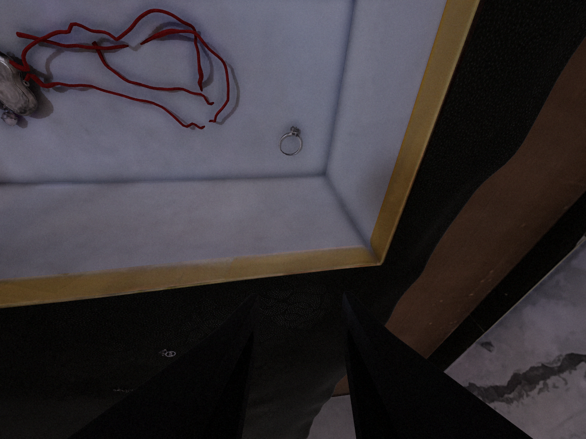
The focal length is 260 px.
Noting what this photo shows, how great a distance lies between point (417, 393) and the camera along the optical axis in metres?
0.051

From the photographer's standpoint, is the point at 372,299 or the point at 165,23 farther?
the point at 372,299

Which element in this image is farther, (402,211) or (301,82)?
(301,82)

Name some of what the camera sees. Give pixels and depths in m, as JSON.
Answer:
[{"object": "red cord", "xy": [30, 75], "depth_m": 0.154}]

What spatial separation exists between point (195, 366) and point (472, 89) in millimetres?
282

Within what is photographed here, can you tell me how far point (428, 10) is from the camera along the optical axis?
10.9 cm

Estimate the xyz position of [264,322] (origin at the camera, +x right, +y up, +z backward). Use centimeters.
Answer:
(-3.8, -14.0, -35.8)

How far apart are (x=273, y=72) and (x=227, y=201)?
98mm

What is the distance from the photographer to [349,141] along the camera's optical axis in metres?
0.189

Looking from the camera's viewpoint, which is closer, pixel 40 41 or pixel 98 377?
pixel 40 41

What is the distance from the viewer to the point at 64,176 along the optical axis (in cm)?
19.6

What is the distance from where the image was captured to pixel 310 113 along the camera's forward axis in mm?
207

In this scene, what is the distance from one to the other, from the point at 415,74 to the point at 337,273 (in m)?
0.247

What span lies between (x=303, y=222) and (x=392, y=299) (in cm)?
28.2

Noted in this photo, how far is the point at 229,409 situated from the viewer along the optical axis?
0.086 m

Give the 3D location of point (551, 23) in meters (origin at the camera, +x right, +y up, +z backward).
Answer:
(0.204, 0.155, -0.208)

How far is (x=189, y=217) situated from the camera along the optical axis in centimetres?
18.2

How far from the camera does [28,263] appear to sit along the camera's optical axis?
14.0 centimetres
